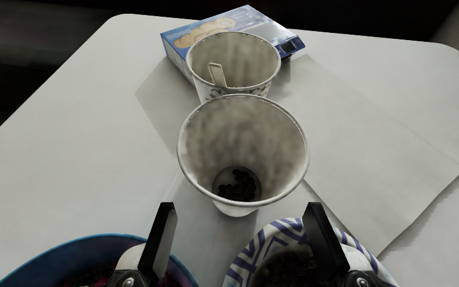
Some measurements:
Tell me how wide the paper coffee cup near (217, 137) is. Somewhere near 0.088 metres.
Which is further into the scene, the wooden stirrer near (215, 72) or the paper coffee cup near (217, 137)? It would be the paper coffee cup.
